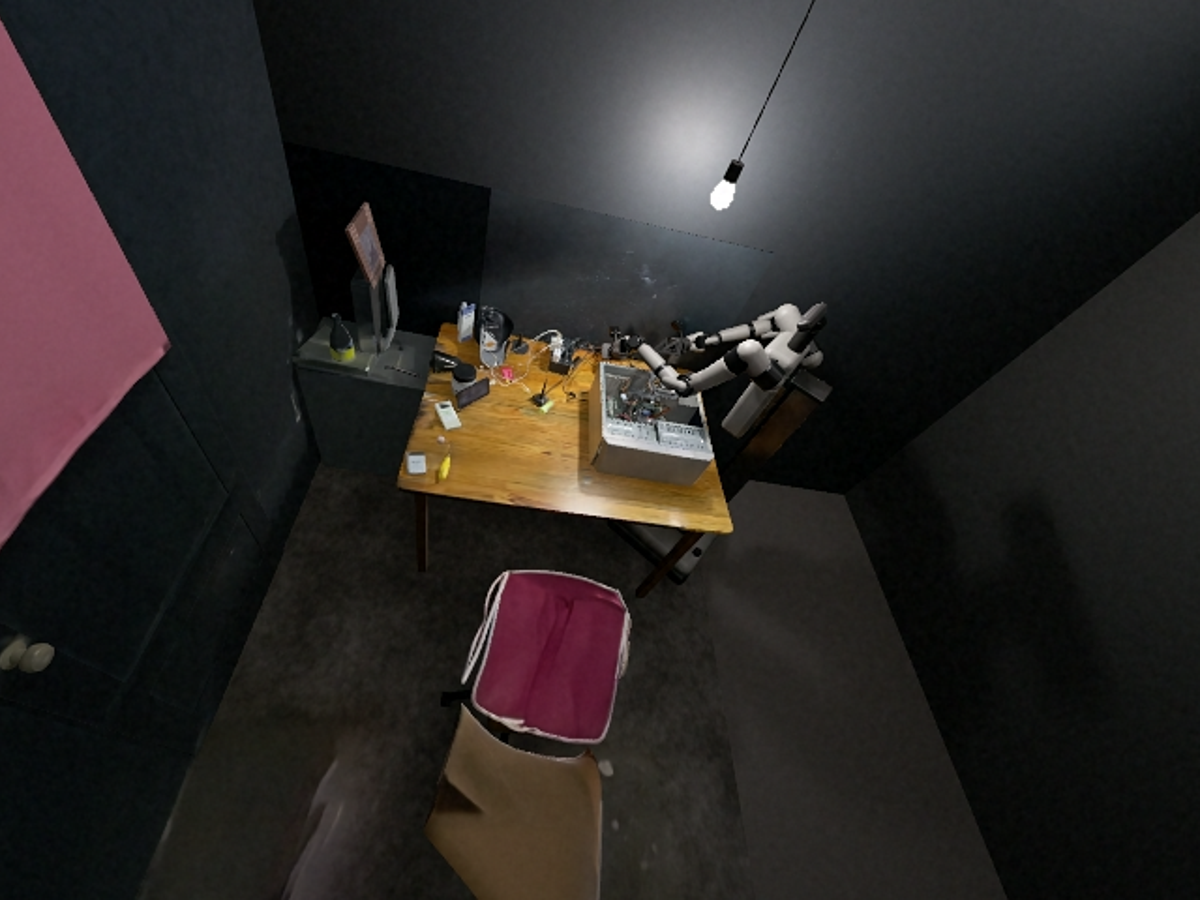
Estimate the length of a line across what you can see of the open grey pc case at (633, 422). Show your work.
Actual span ≈ 46.3 cm
Edge pixels: (588, 415), (708, 435)
Span in pixels = sqrt((708 - 588)^2 + (435 - 415)^2) = 122 px
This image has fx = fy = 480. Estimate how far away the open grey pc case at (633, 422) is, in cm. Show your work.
Depth = focal length * actual span / span in pixels = 480 * 46.3 / 122 = 182.2 cm
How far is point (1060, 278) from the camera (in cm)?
190.3
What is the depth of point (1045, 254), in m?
1.829
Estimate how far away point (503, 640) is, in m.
1.577
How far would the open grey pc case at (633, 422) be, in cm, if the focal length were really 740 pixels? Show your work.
Depth = focal length * actual span / span in pixels = 740 * 46.3 / 122 = 280.8 cm
